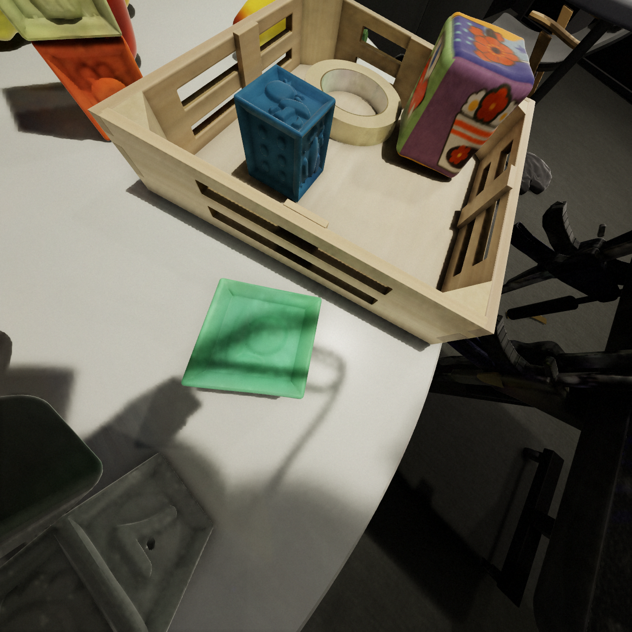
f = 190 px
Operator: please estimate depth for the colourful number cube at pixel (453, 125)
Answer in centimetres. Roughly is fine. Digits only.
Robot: 17
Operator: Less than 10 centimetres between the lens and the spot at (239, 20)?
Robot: nope
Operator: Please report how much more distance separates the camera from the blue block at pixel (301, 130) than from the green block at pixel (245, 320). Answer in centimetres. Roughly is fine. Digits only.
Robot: 3
